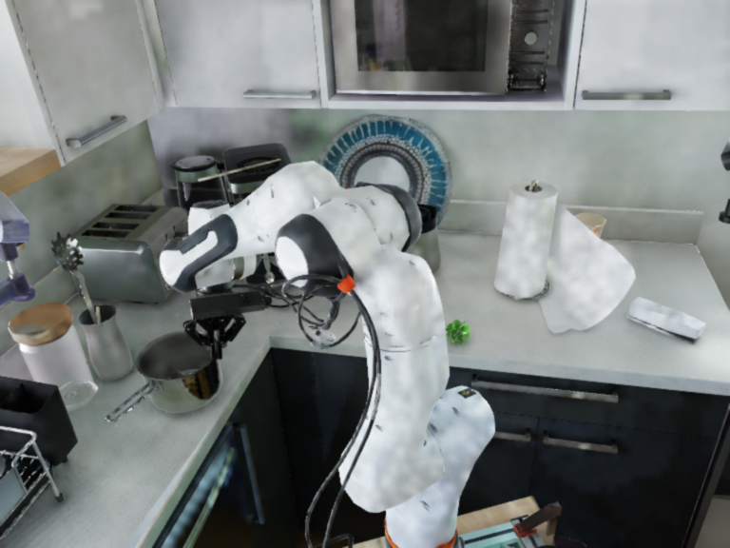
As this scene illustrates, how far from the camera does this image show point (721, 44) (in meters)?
1.209

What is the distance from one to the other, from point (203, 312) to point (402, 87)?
694mm

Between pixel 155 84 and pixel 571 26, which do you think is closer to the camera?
pixel 571 26

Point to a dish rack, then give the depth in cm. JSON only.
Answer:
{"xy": [18, 485], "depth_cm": 99.9}

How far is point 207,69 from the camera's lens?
4.868 ft

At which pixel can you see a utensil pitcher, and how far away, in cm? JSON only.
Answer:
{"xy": [117, 360], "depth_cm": 136.9}

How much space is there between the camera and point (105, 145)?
1.825 meters

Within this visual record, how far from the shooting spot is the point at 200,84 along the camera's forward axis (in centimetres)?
150.7

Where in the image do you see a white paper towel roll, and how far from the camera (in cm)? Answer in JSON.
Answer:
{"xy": [578, 269], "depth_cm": 155.0}

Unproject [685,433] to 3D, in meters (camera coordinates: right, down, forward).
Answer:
(0.748, 0.371, 1.400)

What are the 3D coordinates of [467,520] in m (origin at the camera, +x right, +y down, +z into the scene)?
(0.207, 0.501, 1.218)

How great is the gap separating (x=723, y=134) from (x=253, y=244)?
4.587ft

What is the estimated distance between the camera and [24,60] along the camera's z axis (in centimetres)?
110.1

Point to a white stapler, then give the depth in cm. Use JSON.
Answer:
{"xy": [651, 314], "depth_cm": 143.9}

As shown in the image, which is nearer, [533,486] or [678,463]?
[678,463]

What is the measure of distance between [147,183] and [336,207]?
1.480 meters

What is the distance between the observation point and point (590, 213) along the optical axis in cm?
175.8

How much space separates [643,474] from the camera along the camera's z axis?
1.492m

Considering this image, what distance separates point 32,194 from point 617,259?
147.8 centimetres

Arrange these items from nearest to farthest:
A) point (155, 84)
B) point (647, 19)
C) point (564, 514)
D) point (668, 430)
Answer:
1. point (647, 19)
2. point (668, 430)
3. point (155, 84)
4. point (564, 514)

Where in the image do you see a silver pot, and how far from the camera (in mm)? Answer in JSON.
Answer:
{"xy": [173, 344], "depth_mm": 1360}

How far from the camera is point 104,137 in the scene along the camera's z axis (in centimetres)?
132.9
